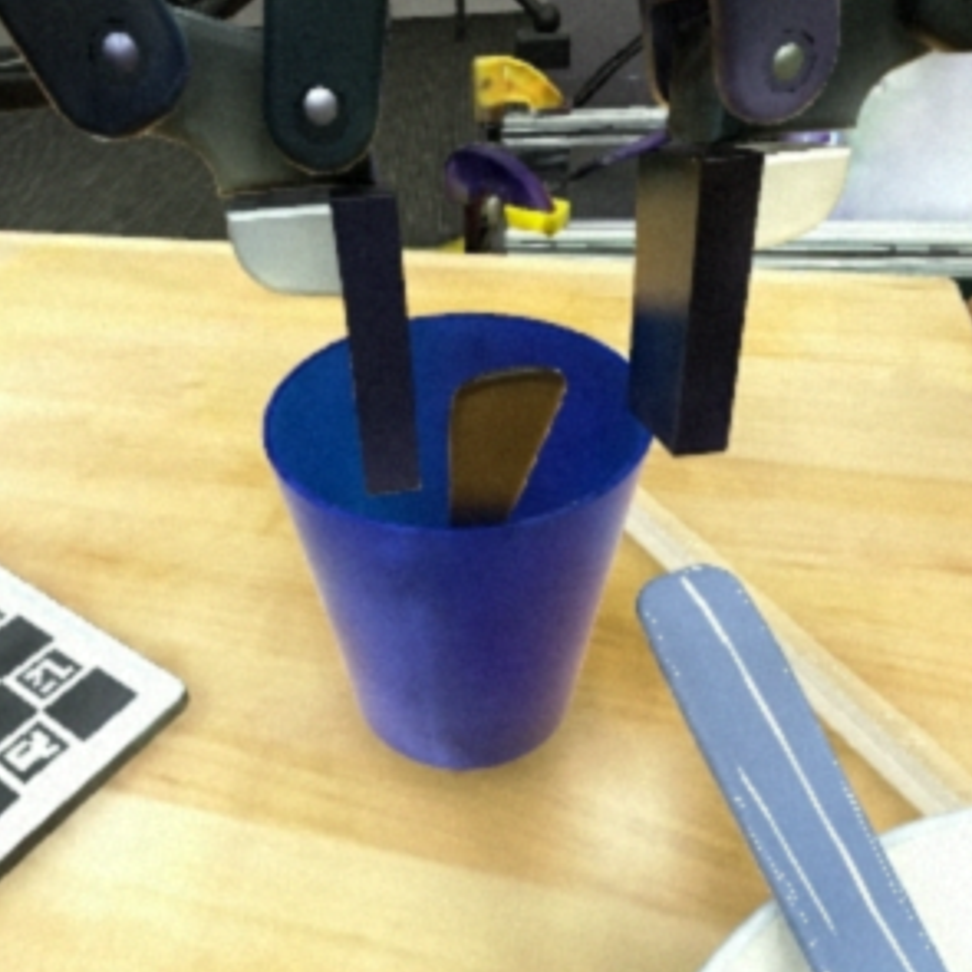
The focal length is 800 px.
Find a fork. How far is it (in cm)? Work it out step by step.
Pixel: (868, 967)
Edge pixels: (810, 970), (918, 913)
Size in the image = sqrt((918 - 810)**2 + (970 - 913)**2) = 122 px
Real size ~ 1.6 cm
Distance from the camera = focal length * real size / size in the image = 800 * 1.6 / 122 = 10.5 cm
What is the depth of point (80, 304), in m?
0.442
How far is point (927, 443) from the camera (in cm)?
30.7
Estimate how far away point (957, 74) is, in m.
0.459
